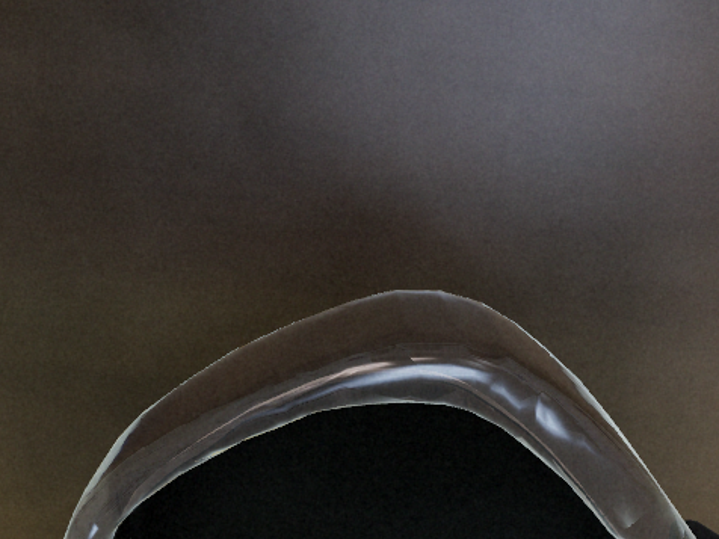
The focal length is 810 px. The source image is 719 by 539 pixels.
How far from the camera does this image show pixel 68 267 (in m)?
0.13

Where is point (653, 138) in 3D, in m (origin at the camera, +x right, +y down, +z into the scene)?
(0.042, -0.019, 0.119)

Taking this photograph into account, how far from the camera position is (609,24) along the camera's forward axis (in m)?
0.11

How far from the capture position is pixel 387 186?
0.399 ft

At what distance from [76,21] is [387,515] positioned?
77mm

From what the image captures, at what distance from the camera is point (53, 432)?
0.14 meters

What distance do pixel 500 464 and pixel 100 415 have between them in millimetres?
75

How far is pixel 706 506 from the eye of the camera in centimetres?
14.9

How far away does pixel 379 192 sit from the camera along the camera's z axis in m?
0.12

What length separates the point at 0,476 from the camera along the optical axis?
142mm

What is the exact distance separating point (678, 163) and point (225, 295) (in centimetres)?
7.1

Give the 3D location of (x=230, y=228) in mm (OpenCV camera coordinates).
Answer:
(-20, -6, 124)

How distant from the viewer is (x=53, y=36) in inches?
4.38

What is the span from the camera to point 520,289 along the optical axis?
0.424ft

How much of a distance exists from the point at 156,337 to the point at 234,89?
4.3 cm

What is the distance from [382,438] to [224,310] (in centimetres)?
4.6

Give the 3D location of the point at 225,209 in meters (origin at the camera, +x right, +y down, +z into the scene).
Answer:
(-0.020, -0.009, 0.122)
